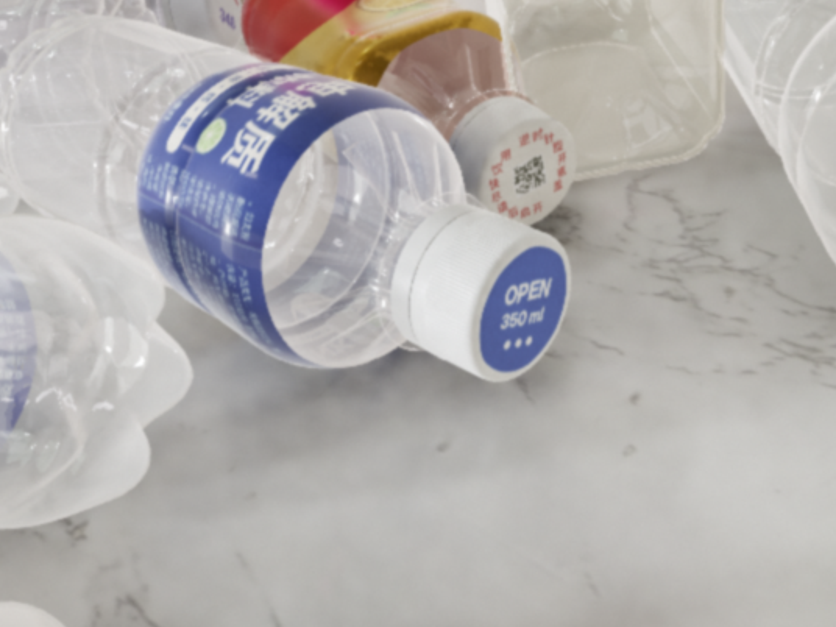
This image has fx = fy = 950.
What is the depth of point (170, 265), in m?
0.204
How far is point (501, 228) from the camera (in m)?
0.172
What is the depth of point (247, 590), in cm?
17.2
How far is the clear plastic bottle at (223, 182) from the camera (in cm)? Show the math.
True span: about 5.4 cm
Edge pixels: (176, 289), (277, 62)
Span in pixels = sqrt((277 - 176)^2 + (289 - 62)^2) = 248 px
Distance = focal length * true span / span in pixels = 950 * 5.4 / 248 = 20.7 cm
